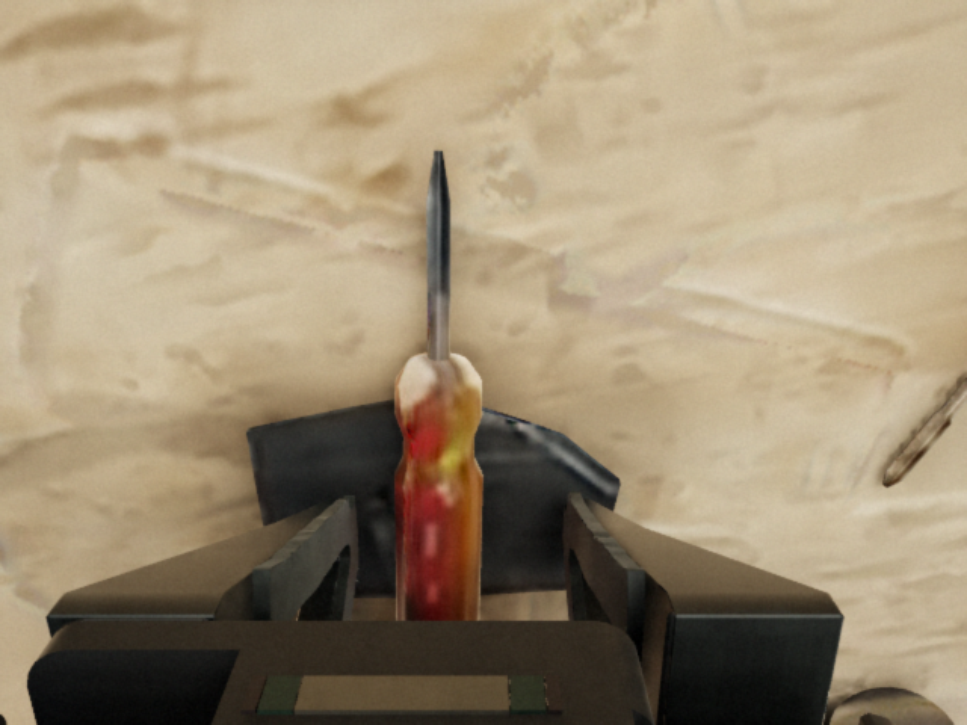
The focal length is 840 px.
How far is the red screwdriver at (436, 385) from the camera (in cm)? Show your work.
Real span ≈ 1.7 cm
Edge pixels: (395, 385), (481, 385)
Apparent span = 481 − 395 = 86 px
Depth = focal length × real span ÷ apparent span = 840 × 1.7 ÷ 86 = 16.6 cm
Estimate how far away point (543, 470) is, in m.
0.182
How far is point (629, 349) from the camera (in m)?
0.176
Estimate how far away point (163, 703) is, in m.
0.098
